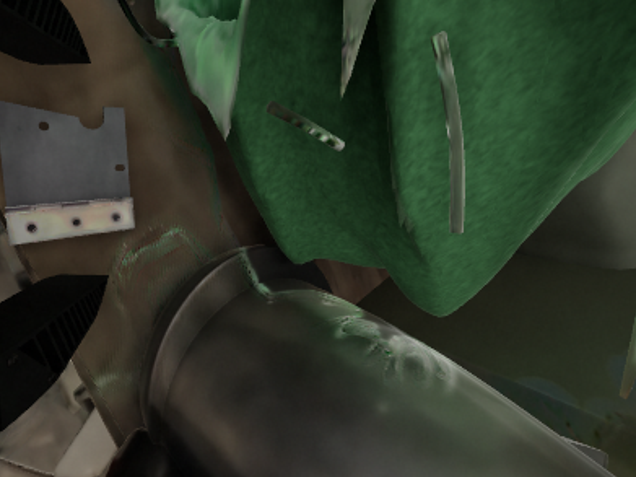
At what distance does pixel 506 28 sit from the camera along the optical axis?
0.327 ft

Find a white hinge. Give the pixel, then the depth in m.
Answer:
[52,228], 0.148 m

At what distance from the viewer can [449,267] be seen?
7.41 inches

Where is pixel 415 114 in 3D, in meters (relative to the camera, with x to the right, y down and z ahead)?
(0.028, -0.041, 0.110)

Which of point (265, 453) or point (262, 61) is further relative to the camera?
point (265, 453)

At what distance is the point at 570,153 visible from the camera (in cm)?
14.2

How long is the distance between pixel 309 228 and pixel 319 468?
10.2 centimetres

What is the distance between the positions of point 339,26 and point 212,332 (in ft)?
0.525

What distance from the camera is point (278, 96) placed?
12.1 centimetres

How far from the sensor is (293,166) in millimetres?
149

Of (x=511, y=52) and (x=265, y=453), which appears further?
(x=265, y=453)

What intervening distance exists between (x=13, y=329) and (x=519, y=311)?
32.4cm

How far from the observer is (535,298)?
0.318 metres

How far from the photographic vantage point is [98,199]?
164mm

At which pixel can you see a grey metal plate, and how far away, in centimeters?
(26, 157), 13.7 centimeters

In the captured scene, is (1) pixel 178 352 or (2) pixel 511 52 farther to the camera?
(1) pixel 178 352

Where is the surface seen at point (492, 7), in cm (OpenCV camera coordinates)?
(4.4, -6.3, 9.4)

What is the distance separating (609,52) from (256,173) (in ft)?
0.398

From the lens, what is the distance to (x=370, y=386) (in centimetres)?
14.8
